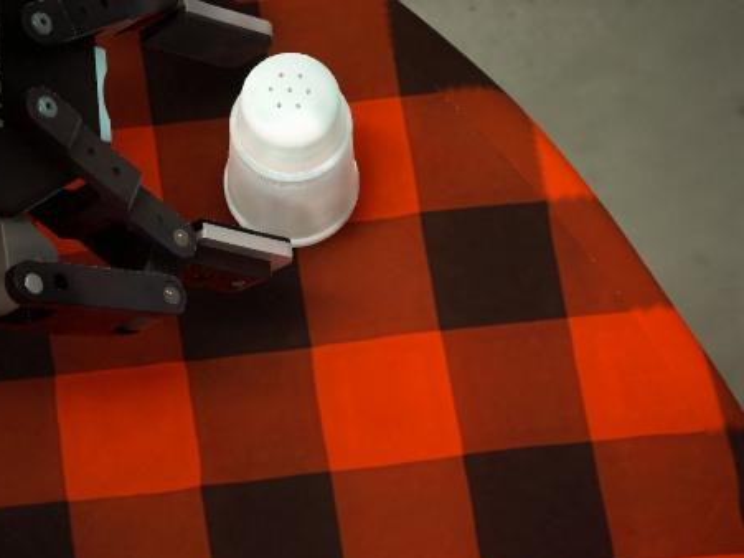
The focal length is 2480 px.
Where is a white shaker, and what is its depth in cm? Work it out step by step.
Position in the image: (307, 121)
Opposite edges: (229, 150), (353, 150)
Size in the image = 353 - 229 = 124 px
Actual size ~ 3.7 cm
Depth = focal length * actual size / size in the image = 2480 * 3.7 / 124 = 74.0 cm
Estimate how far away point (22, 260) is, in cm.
66.8
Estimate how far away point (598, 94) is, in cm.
160.9
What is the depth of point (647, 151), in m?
1.595
